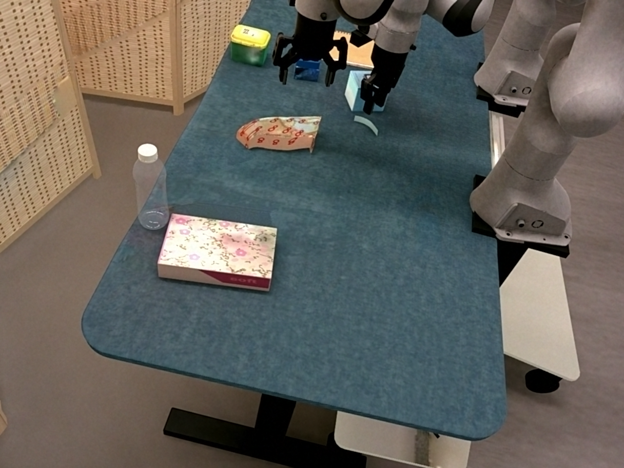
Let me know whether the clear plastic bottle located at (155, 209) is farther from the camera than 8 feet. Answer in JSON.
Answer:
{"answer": false}
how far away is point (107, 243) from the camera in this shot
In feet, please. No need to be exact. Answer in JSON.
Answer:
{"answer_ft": 6}
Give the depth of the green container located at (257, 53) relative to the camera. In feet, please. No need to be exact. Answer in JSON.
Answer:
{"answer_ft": 5}
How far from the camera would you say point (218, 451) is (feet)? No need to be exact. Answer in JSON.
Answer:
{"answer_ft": 5}
